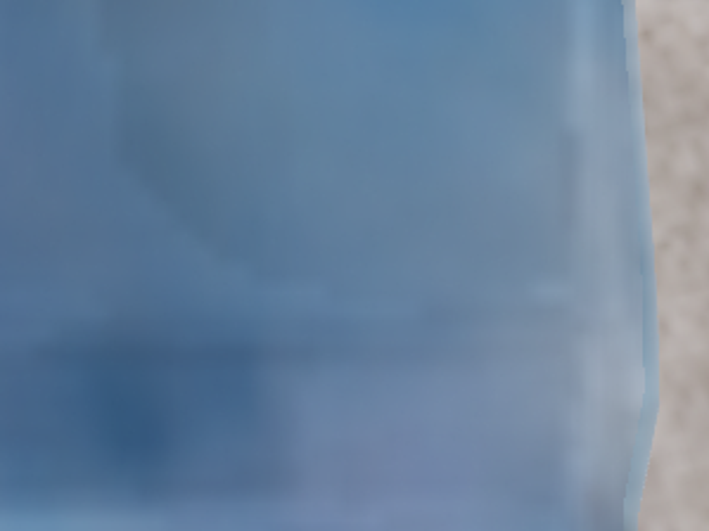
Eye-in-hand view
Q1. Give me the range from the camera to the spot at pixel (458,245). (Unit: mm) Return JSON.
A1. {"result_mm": 61}

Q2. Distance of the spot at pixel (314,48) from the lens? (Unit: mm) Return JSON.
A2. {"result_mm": 65}

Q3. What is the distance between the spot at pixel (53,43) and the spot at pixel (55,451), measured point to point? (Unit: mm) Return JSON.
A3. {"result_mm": 20}

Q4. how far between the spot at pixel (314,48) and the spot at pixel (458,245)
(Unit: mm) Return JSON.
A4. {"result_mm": 12}

